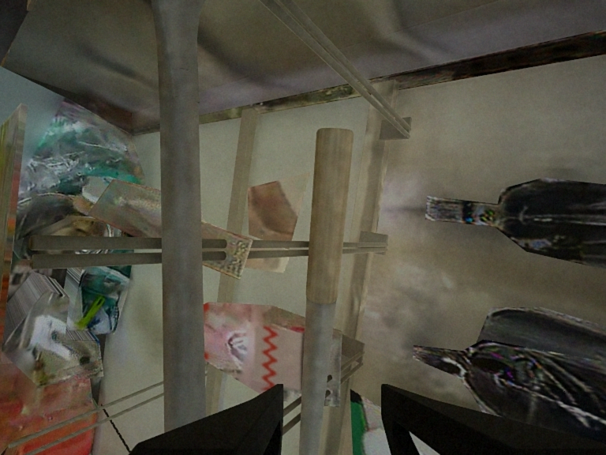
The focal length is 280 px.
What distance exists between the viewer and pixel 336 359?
274 mm

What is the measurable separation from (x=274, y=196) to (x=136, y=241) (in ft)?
0.52

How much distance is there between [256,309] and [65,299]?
0.67 m

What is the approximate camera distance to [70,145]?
0.64m

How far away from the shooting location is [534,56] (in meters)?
0.27

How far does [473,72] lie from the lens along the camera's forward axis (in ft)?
1.00

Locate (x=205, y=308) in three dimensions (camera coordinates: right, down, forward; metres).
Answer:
(-0.127, 0.106, 0.366)

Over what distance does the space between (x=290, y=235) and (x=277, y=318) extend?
0.12 meters

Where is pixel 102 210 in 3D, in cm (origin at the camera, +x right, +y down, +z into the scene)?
(-18.4, -1.6, 25.7)

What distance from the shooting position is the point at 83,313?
2.582ft

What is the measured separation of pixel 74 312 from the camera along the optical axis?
0.77 meters

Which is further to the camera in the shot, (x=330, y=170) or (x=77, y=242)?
(x=330, y=170)

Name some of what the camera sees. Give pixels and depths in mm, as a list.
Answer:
- reddish-brown flat panel (278, 220): 254 mm
- grey ladle (184, 161): 97 mm
- long-handled utensil (325, 193): 172 mm

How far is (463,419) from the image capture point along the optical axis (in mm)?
65

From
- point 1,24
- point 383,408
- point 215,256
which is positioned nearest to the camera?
point 383,408

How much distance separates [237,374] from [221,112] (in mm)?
506

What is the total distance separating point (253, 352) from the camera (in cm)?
32.6
